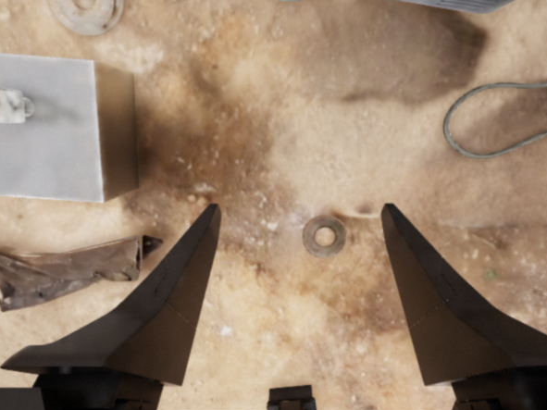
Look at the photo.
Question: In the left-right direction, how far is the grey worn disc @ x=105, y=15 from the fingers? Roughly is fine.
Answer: Left: 8 in.

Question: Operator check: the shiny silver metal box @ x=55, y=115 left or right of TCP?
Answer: Left.

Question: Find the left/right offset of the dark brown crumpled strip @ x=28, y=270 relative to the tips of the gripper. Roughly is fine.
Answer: Left: 13 in.

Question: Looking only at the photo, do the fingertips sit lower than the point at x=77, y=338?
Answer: No.

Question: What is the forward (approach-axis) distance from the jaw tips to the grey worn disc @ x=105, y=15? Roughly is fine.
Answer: 9 in.

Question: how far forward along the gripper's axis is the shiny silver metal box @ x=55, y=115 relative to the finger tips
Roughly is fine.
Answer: 5 in.

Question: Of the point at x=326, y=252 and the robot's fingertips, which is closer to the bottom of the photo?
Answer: The point at x=326, y=252.

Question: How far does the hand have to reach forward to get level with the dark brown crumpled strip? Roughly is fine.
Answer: 2 in.

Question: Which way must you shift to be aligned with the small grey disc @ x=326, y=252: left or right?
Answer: Right.

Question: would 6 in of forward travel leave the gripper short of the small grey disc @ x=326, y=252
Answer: No.

